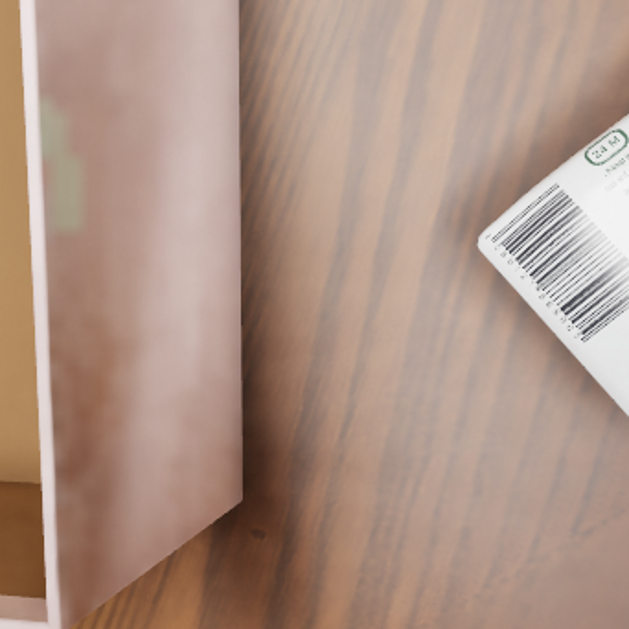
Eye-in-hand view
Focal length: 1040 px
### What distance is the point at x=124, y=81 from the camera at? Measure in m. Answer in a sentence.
The camera is separated from the point at x=124, y=81 by 0.181 meters.

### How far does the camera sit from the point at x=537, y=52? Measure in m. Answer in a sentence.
Along the camera's viewing axis, the point at x=537, y=52 is 0.235 meters out.

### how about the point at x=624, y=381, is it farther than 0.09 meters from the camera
yep

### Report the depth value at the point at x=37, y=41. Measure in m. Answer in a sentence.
From where the picture was taken, the point at x=37, y=41 is about 0.150 meters away.

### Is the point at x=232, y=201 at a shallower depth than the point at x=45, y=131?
nope

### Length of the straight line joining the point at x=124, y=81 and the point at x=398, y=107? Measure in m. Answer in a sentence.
A straight line from the point at x=124, y=81 to the point at x=398, y=107 would be 0.079 meters long.

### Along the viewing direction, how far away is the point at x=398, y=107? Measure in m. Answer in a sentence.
From where the picture was taken, the point at x=398, y=107 is about 0.242 meters away.

